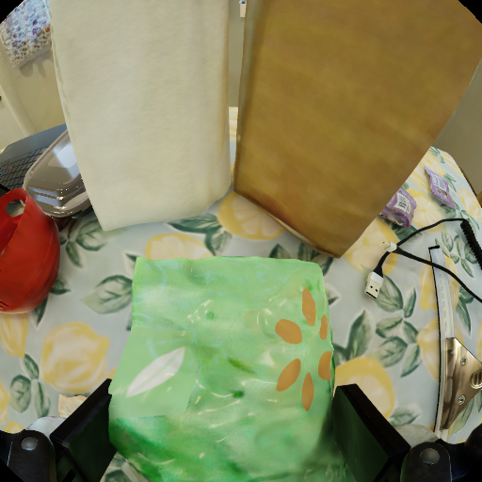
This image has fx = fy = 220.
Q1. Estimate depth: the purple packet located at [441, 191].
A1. 22.3 cm

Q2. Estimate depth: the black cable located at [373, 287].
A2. 16.5 cm

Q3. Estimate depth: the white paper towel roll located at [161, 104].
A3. 10.1 cm

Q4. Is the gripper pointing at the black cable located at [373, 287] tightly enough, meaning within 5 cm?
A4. no

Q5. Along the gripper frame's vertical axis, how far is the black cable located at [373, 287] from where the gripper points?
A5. 2.2 cm up

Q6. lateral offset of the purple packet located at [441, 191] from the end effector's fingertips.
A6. 28.9 cm right

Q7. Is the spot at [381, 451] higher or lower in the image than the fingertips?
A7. lower

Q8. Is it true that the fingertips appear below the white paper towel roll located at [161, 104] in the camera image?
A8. yes

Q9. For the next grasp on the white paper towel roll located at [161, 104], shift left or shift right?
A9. left

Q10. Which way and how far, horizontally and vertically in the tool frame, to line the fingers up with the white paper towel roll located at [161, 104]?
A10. 4.0 cm left; 13.5 cm up

